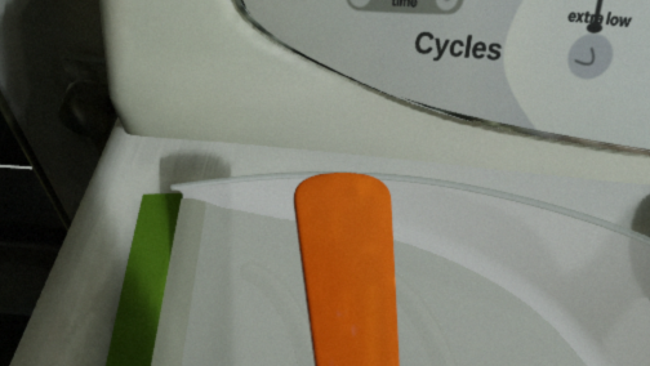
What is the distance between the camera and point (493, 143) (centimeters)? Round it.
28 centimeters, roughly.
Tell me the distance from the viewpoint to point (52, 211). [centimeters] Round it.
Point (52, 211) sits about 133 centimeters away.
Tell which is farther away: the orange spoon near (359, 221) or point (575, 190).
Point (575, 190) is more distant.
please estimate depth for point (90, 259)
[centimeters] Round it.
The camera is 28 centimeters from point (90, 259).
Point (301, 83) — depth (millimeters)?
The depth is 276 millimeters.
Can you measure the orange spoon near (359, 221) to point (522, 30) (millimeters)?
Roughly 111 millimeters.
